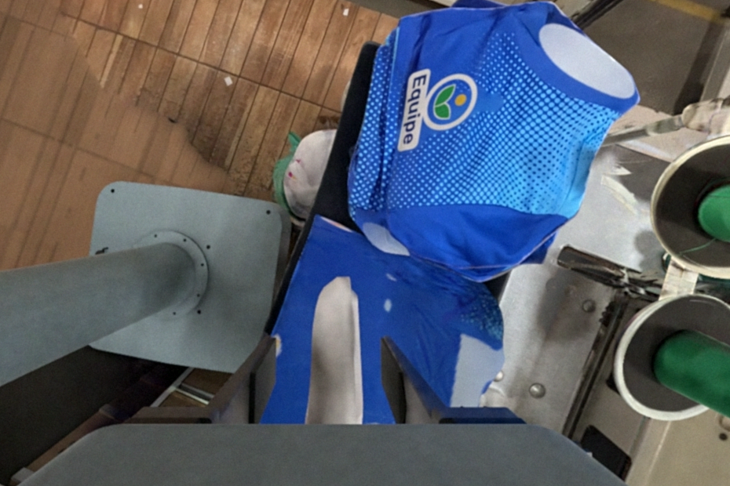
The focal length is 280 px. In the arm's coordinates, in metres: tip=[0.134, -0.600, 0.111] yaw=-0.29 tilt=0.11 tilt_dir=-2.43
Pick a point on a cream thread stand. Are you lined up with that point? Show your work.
Cream thread stand: at (685, 244)
Spot straight below the gripper: (329, 349)
Gap right in the image ≈ 0.302 m
Gap up in the image ≈ 0.070 m
Image right, in the arm's axes = (cos(yaw), sin(yaw)) = (cos(-0.29), sin(-0.29)) = (0.958, -0.286)
Image up, in the arm's axes = (-sin(yaw), cos(yaw)) = (0.286, 0.958)
Move = gap right × image right + gap up × image up = 0.302 × (0.958, -0.286) + 0.070 × (0.286, 0.958) = (0.309, -0.019) m
Target = tip + move = (0.134, -0.600) + (0.309, -0.019) = (0.443, -0.619) m
Length of the move = √(0.309² + (-0.019)²) = 0.310 m
Lined up (within 0.02 m)? 0.310 ≥ 0.02, so no
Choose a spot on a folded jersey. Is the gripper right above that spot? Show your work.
Folded jersey: at (361, 166)
Spot straight below the gripper: (329, 349)
Gap right in the image ≈ 0.030 m
Gap up in the image ≈ 0.153 m
Image right, in the arm's axes = (cos(yaw), sin(yaw)) = (cos(-0.29), sin(-0.29)) = (0.958, -0.286)
Image up, in the arm's axes = (-sin(yaw), cos(yaw)) = (0.286, 0.958)
Move = gap right × image right + gap up × image up = 0.030 × (0.958, -0.286) + 0.153 × (0.286, 0.958) = (0.072, 0.138) m
Target = tip + move = (0.134, -0.600) + (0.072, 0.138) = (0.206, -0.462) m
Length of the move = √(0.072² + 0.138²) = 0.156 m
Lined up (within 0.02 m)? 0.156 ≥ 0.02, so no
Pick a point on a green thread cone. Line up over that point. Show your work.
Green thread cone: at (702, 357)
Spot straight below the gripper: (329, 349)
Gap right in the image ≈ 0.283 m
Gap up in the image ≈ -0.014 m
Image right, in the arm's axes = (cos(yaw), sin(yaw)) = (cos(-0.29), sin(-0.29)) = (0.958, -0.286)
Image up, in the arm's axes = (-sin(yaw), cos(yaw)) = (0.286, 0.958)
Move = gap right × image right + gap up × image up = 0.283 × (0.958, -0.286) + (-0.014) × (0.286, 0.958) = (0.267, -0.094) m
Target = tip + move = (0.134, -0.600) + (0.267, -0.094) = (0.401, -0.694) m
Length of the move = √(0.267² + (-0.094)²) = 0.283 m
Lined up before moving (within 0.02 m)? 0.283 ≥ 0.02, so no
